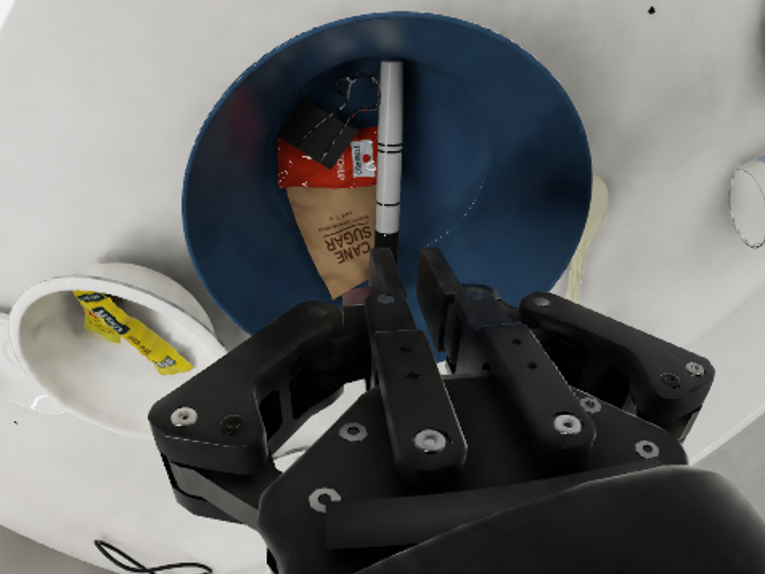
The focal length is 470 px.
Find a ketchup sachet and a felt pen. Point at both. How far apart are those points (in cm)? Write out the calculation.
Ketchup sachet: at (362, 147), depth ≈ 22.8 cm
Felt pen: at (394, 111), depth ≈ 20.6 cm
Gap across the image ≈ 1.9 cm
Depth gap = 22.8 - 20.6 = 2.2 cm
Straight-line distance = √(gap across the image² + depth gap²) = √(1.9² + 2.2²) = 2.9 cm
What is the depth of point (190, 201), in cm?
17.7
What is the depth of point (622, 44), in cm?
20.9
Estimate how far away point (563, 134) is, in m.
0.178
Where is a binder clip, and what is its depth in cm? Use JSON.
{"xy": [323, 129], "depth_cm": 21.8}
